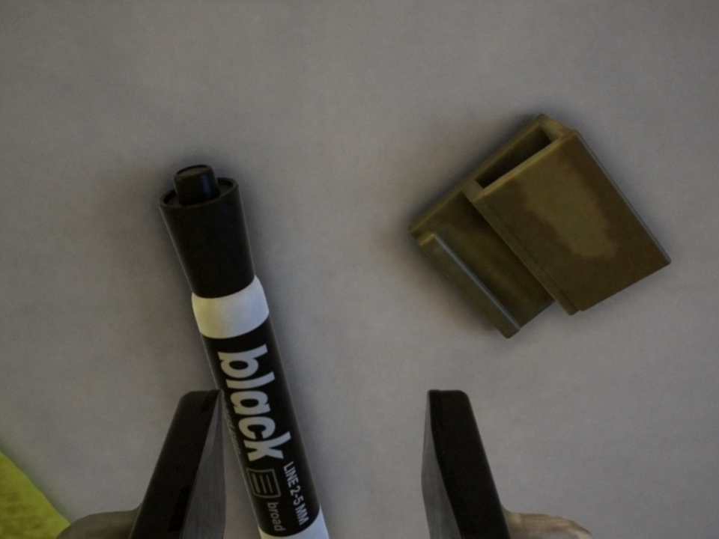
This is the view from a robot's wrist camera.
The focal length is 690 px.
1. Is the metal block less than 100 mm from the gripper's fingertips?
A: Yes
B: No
A
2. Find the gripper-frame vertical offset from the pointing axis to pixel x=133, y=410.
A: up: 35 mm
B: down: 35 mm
B
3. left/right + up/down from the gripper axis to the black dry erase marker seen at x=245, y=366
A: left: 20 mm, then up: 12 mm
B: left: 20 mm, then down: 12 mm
B
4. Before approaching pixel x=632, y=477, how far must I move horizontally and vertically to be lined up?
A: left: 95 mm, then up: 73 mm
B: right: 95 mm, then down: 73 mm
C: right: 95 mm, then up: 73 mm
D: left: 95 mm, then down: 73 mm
B
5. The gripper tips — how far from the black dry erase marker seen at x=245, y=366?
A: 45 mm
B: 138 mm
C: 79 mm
A
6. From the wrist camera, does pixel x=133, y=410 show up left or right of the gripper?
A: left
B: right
A
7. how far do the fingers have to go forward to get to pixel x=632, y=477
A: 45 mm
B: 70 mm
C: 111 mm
B
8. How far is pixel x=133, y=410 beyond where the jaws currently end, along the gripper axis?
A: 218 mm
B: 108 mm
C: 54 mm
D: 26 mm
C
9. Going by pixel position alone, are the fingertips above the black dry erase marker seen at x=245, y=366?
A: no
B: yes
A
